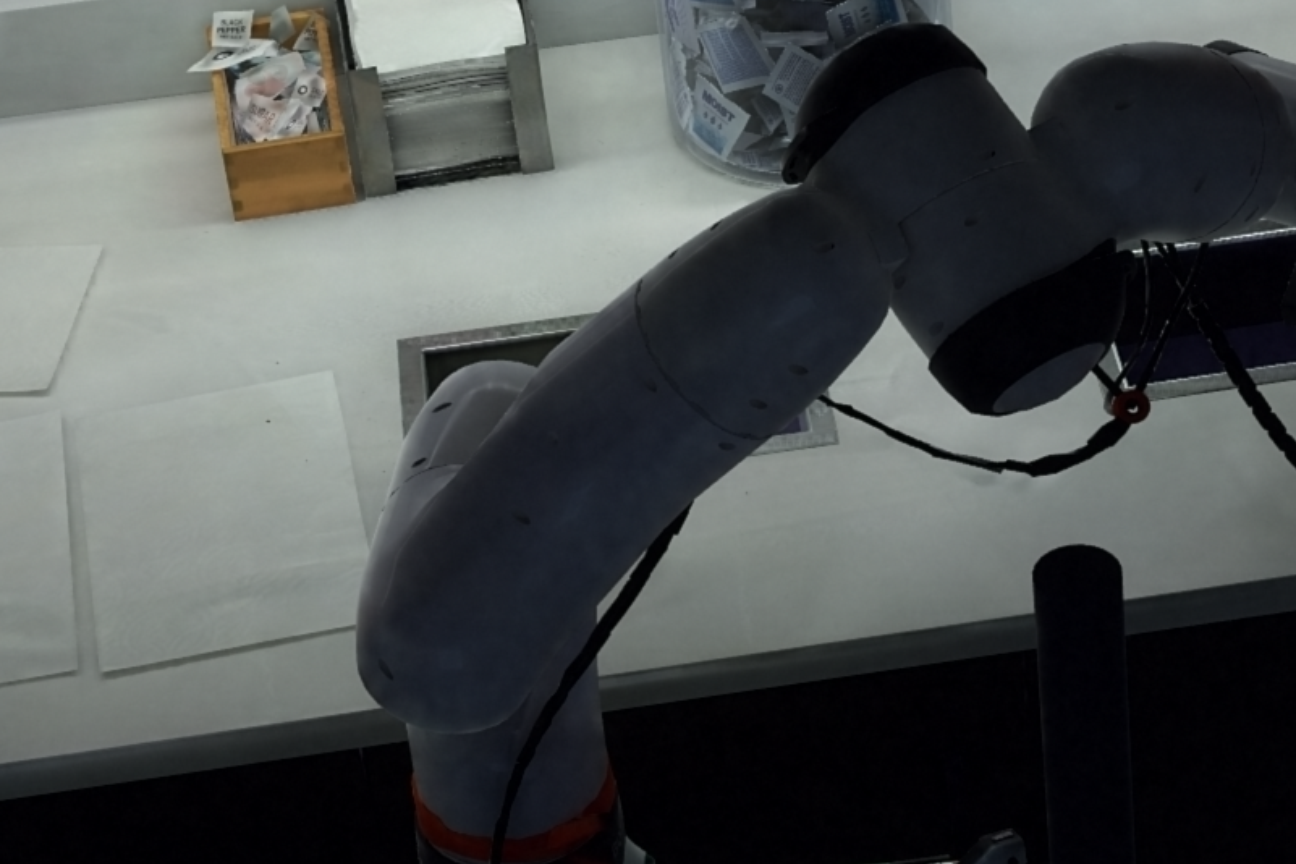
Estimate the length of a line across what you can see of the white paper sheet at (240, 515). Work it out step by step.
Physical size ~ 17.9 cm
Opposite edges: (87, 545), (357, 494)
Apparent size = sqrt((357 - 87)**2 + (545 - 494)**2) = 275 px
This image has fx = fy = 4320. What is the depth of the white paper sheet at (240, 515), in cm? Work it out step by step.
Depth = focal length * physical size / apparent size = 4320 * 17.9 / 275 = 281.2 cm
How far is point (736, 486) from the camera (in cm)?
286.4
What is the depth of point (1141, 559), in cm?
277.8
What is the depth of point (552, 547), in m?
2.28
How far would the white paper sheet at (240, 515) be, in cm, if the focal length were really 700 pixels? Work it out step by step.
Depth = focal length * physical size / apparent size = 700 * 17.9 / 275 = 45.6 cm
